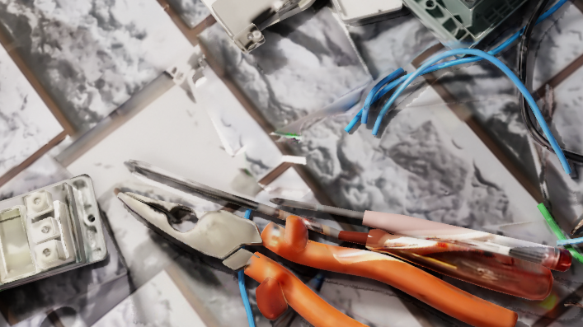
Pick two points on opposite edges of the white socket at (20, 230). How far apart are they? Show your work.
Actual span ≈ 5.0 cm
Opposite edges: (11, 197), (36, 280)
Span in the image = √((36 - 11)² + (280 - 197)²) = 87 px
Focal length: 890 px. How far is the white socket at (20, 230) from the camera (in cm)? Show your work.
Distance = focal length · actual span / span in the image = 890 · 5.0 / 87 = 51.1 cm
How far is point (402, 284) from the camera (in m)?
0.469
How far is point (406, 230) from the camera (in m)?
0.479
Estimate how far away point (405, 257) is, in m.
0.475
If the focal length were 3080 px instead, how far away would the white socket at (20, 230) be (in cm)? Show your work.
Distance = focal length · actual span / span in the image = 3080 · 5.0 / 87 = 177.0 cm
